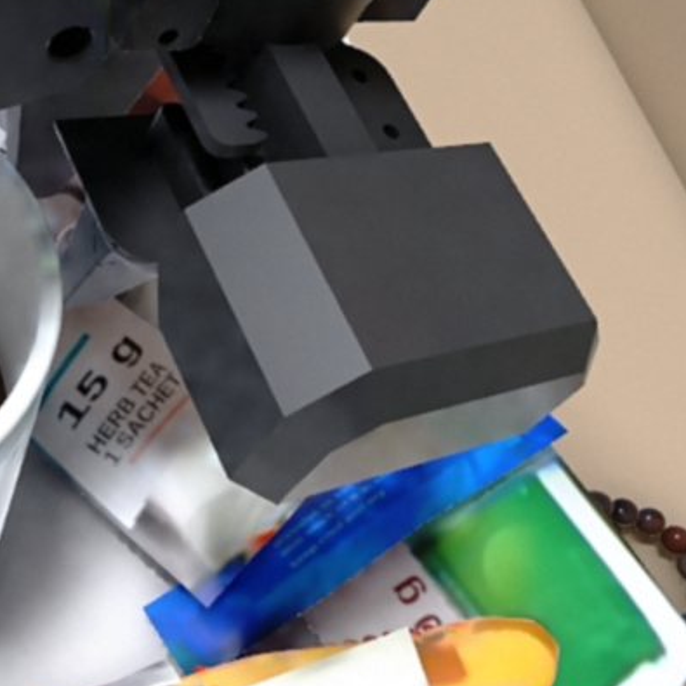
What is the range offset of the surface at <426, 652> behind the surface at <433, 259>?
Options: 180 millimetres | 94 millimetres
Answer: 94 millimetres
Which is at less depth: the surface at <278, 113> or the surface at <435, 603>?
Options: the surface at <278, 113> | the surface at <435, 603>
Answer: the surface at <278, 113>
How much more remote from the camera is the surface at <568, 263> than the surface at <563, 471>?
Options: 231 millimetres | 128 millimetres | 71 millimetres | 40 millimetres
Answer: 231 millimetres
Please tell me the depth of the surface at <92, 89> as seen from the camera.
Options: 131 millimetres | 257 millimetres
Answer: 257 millimetres
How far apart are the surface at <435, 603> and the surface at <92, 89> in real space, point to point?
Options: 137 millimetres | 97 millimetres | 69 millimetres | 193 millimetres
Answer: 137 millimetres
